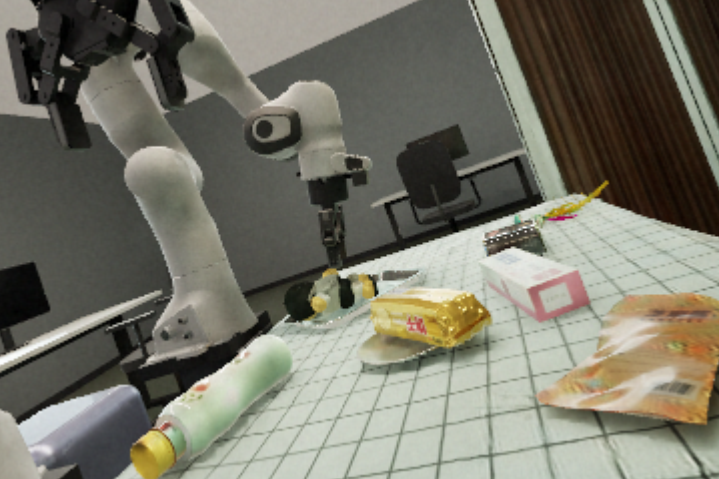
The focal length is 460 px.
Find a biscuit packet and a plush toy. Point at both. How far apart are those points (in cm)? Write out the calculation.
Biscuit packet: pixel (439, 317), depth ≈ 47.4 cm
Plush toy: pixel (335, 293), depth ≈ 81.0 cm
Difference across the image ≈ 13.0 cm
Depth difference = 81.0 - 47.4 = 33.6 cm
Total distance = √(difference across the image² + depth difference²) = √(13.0² + 33.6²) = 36.0 cm
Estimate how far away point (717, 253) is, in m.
0.490
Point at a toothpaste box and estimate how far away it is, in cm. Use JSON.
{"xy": [527, 285], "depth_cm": 49.2}
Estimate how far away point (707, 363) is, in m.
0.298
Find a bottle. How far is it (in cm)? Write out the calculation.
Position in the image: (249, 379)
Opposite edges: (206, 376), (237, 418)
Size in pixels = √((237 - 206)² + (418 - 376)²) = 52 px
Actual size ≈ 5.6 cm
Distance = focal length · actual size / size in pixels = 460 · 5.6 / 52 = 49.5 cm
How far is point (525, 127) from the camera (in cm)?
119.3
